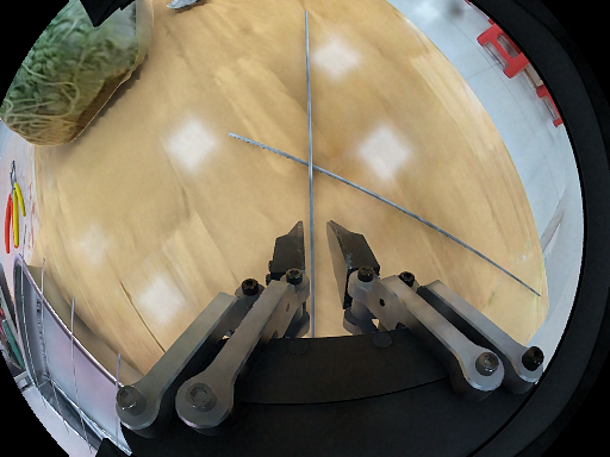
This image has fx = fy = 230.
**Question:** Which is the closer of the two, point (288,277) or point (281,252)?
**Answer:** point (288,277)

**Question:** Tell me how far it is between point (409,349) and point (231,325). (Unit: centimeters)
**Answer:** 4.2

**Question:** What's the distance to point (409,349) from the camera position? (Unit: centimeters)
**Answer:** 4.1

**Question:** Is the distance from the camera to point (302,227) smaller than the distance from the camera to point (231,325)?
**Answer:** Nope.

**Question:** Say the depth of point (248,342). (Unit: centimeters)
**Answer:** 3.9

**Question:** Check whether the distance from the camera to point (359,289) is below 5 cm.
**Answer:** Nope.

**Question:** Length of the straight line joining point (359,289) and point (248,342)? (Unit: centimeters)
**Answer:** 3.8

